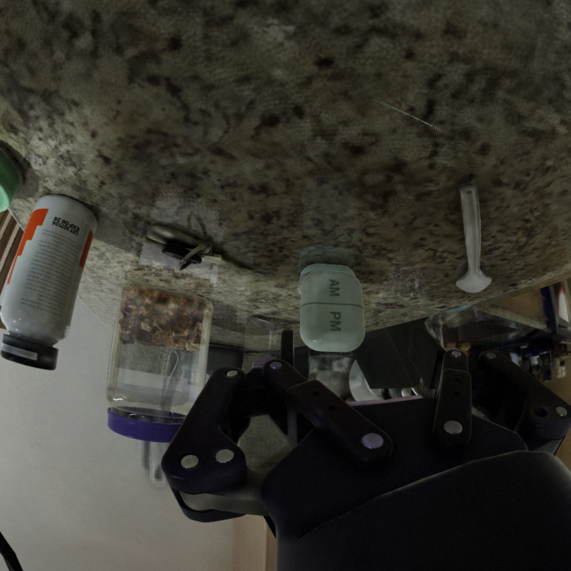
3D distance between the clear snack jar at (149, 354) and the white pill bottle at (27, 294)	17 centimeters.
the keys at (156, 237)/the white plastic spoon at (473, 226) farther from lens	The keys.
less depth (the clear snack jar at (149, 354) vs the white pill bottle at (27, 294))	The white pill bottle.
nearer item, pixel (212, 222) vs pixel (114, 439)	Pixel (212, 222).
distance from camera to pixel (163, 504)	72 centimeters.
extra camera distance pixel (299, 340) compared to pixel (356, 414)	53 centimeters.
